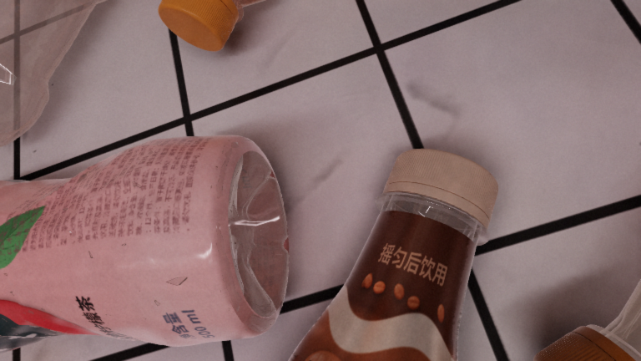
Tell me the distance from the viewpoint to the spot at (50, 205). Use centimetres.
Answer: 11.8
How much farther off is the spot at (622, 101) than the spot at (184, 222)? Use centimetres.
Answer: 5.1
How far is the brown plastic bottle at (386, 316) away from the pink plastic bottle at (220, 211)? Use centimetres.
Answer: 5.3
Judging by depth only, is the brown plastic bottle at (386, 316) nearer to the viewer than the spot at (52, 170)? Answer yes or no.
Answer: Yes.
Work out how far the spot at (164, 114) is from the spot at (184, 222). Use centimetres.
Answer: 11.4
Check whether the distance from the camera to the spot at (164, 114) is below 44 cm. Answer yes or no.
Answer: Yes.
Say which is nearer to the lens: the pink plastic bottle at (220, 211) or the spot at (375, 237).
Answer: pink plastic bottle at (220, 211)
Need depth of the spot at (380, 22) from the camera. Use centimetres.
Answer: 18.5
